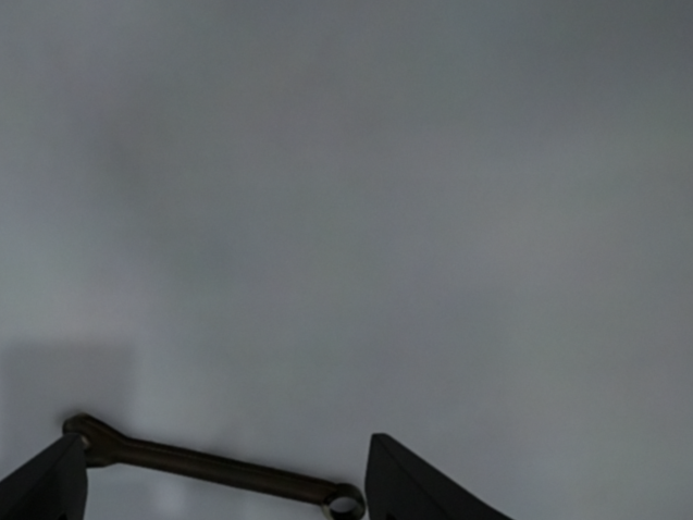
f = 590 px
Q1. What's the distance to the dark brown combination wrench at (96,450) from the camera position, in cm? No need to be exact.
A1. That's 21 centimeters.

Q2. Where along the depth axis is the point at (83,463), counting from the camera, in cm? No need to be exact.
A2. That's 10 centimeters.

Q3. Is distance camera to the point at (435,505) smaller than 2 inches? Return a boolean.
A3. false

